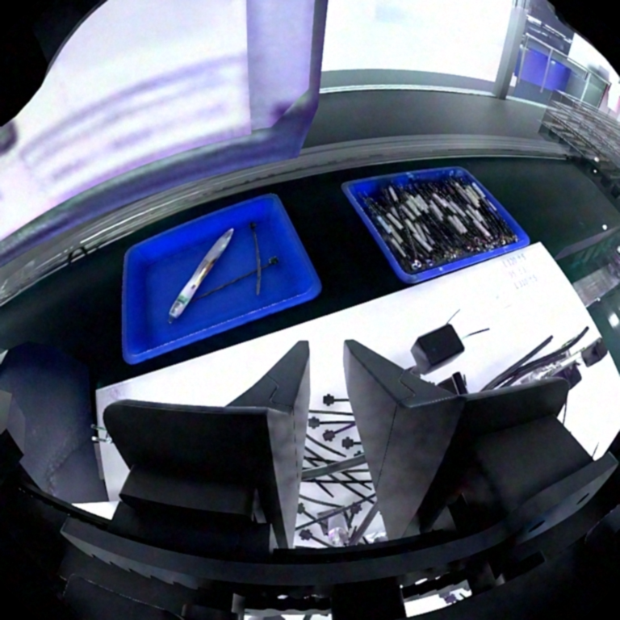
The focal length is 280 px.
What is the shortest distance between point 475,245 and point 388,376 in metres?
0.32

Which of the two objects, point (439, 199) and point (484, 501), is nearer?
point (484, 501)

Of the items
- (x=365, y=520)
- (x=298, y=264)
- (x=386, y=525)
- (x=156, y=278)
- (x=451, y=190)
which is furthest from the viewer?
(x=451, y=190)

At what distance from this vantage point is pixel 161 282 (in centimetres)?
33.1

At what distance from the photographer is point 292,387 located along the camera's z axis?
0.07 metres

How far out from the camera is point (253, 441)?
0.04 meters

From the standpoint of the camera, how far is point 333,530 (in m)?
0.14

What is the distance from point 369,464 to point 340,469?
99 mm

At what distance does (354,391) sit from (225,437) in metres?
0.06

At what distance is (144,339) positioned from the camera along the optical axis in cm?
28.7

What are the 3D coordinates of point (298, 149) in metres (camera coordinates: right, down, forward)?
(-0.003, -0.040, 0.063)

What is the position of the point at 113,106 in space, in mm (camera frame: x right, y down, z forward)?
(-36, -38, 34)

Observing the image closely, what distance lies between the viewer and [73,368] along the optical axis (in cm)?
24.3

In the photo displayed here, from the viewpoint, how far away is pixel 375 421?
7.2 centimetres

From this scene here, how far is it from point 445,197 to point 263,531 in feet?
1.38

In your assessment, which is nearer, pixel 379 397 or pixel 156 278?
pixel 379 397

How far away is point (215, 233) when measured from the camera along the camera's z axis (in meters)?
0.36
